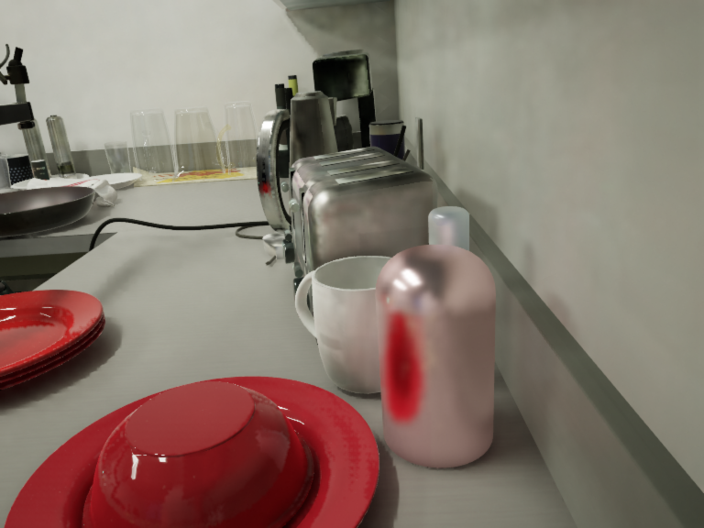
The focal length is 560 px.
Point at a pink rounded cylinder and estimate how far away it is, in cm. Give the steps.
Position in the image: (451, 363)
Edge pixels: (435, 244), (435, 467)
Apparent size = 467 - 244 = 223 px
Actual size: about 16.8 cm
Depth = focal length * actual size / apparent size = 560 * 16.8 / 223 = 42.2 cm
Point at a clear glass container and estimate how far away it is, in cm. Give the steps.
Position in the image: (234, 114)
Edge pixels: (237, 101), (237, 175)
Apparent size = 175 - 101 = 74 px
Actual size: about 22.4 cm
Depth = focal length * actual size / apparent size = 560 * 22.4 / 74 = 169.5 cm
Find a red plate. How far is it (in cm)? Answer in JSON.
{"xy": [33, 327], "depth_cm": 69.2}
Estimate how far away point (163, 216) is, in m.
1.303
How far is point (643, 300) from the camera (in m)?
0.299
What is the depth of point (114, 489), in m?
0.359
